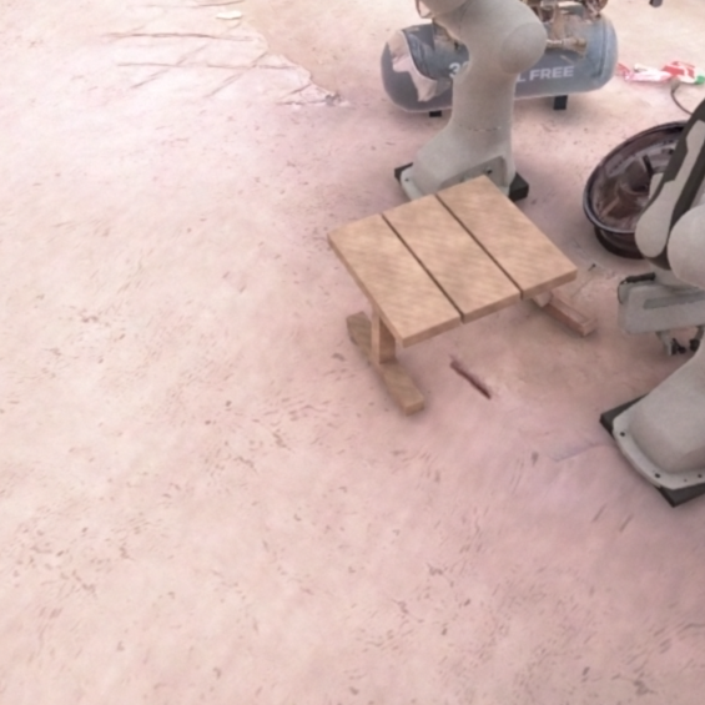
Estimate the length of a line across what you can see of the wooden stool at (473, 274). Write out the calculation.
Physical size ≈ 36.2 cm
Opposite edges: (350, 332), (550, 240)
Apparent size = √((550 − 350)² + (332 − 240)²) = 220 px
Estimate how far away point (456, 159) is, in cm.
174.1
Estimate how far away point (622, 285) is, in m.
1.463
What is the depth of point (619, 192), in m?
1.699
